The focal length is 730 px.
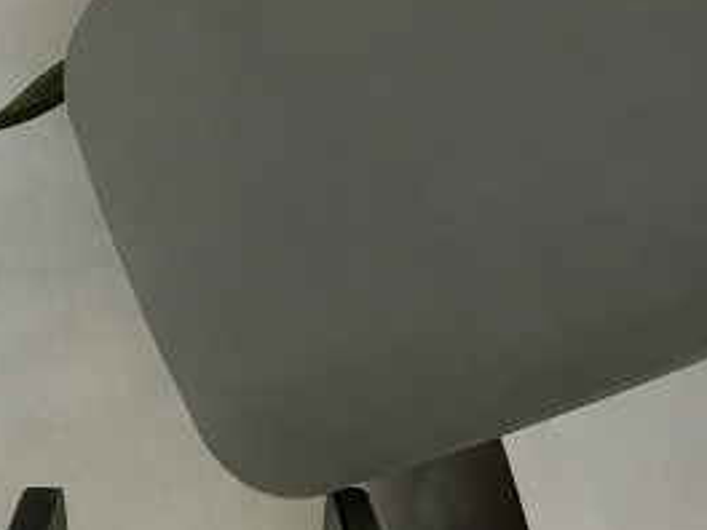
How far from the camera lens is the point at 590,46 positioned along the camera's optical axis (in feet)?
0.308

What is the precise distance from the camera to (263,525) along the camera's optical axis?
0.539m

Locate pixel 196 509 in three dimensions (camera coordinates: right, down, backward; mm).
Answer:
(-112, 178, -497)

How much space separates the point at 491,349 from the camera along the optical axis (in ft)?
0.342

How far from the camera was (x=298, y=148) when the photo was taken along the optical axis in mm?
116

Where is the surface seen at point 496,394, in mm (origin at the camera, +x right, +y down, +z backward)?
(21, 18, -104)

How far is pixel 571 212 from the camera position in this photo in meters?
0.097

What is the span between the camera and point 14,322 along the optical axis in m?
0.437

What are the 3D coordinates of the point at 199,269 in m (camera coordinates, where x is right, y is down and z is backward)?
(-0.027, 0.001, -0.128)

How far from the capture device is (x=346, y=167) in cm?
11.3

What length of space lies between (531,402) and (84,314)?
1.426ft

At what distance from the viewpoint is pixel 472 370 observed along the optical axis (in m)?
0.106

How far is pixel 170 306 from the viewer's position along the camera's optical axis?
0.132 metres
